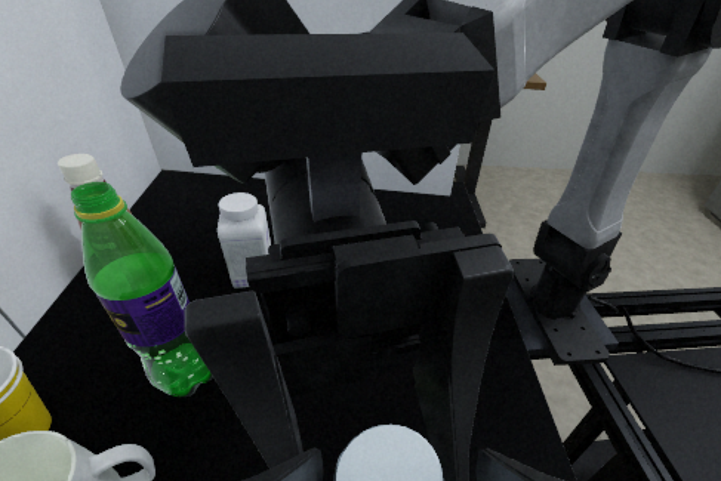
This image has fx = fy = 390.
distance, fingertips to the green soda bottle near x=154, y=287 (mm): 283
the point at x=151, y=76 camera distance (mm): 141
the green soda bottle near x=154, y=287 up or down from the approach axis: down
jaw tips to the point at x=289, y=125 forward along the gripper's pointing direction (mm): 37
